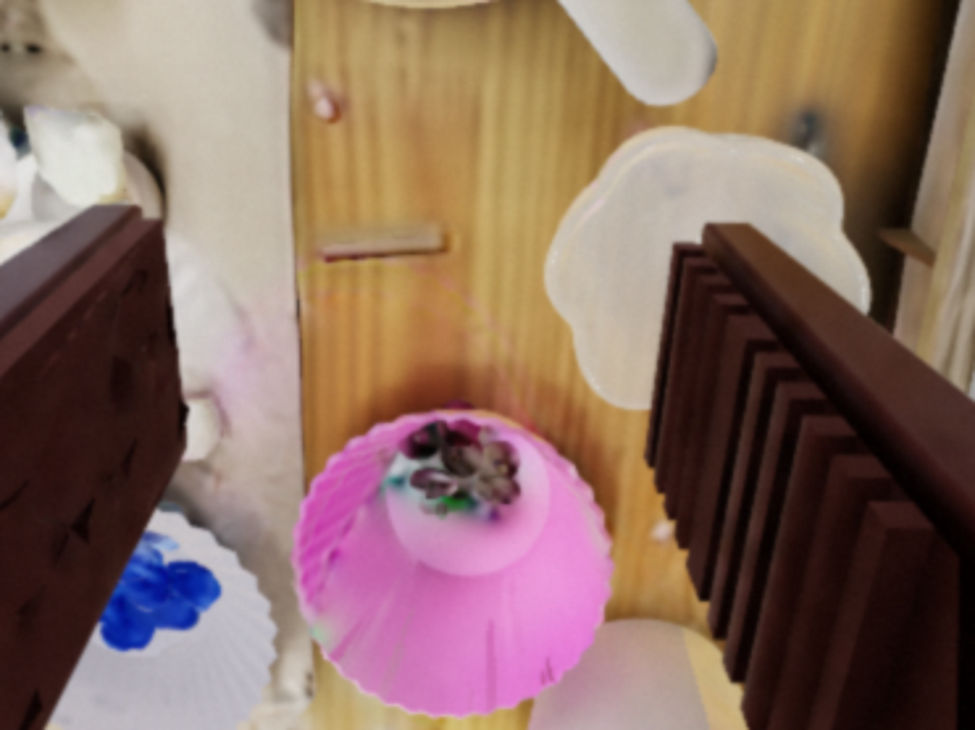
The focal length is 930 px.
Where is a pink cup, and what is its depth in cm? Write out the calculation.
Position in the image: (461, 615)
Edge pixels: (299, 604), (604, 521)
Size in pixels = sqrt((604 - 299)^2 + (604 - 521)^2) = 316 px
Real size: about 7.5 cm
Depth = focal length * real size / size in pixels = 930 * 7.5 / 316 = 22.1 cm
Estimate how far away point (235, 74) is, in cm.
20.1
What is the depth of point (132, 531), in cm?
6.7
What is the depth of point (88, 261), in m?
0.063
